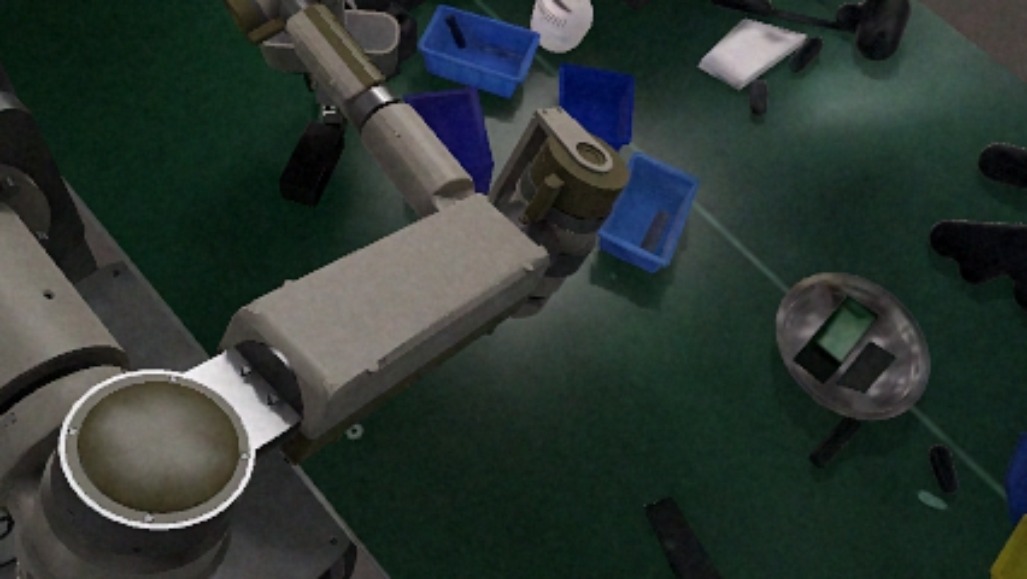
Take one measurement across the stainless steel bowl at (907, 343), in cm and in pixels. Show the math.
True size ≈ 18.7 cm
Edges: (793, 287), (911, 405)
Apparent size = √((911 - 793)² + (405 - 287)²) = 167 px
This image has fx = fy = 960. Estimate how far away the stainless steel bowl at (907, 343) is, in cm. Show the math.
Distance from the camera = focal length · true size / apparent size = 960 · 18.7 / 167 = 107.5 cm
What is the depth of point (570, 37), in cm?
131.6
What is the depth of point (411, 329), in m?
0.527
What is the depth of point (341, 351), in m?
0.493
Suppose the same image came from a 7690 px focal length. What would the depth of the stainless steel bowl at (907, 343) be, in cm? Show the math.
Distance from the camera = focal length · true size / apparent size = 7690 · 18.7 / 167 = 861.1 cm
